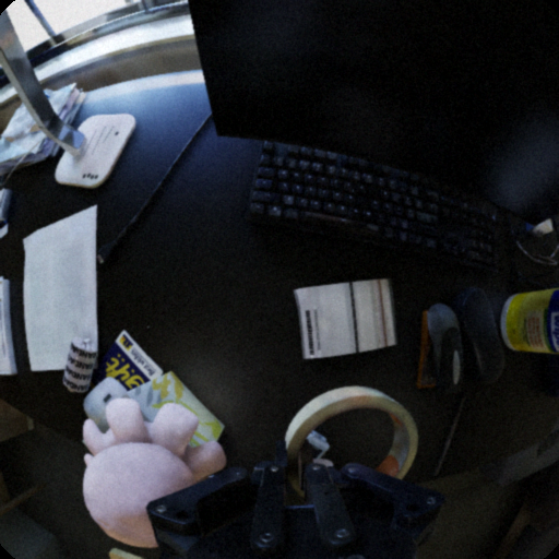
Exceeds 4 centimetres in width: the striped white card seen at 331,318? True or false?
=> true
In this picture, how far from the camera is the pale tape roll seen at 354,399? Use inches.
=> approx. 5.9 inches
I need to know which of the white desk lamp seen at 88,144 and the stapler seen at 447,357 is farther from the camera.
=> the white desk lamp
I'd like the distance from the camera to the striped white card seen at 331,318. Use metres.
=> approx. 0.360 metres
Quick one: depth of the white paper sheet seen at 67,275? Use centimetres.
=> approx. 37.0 centimetres
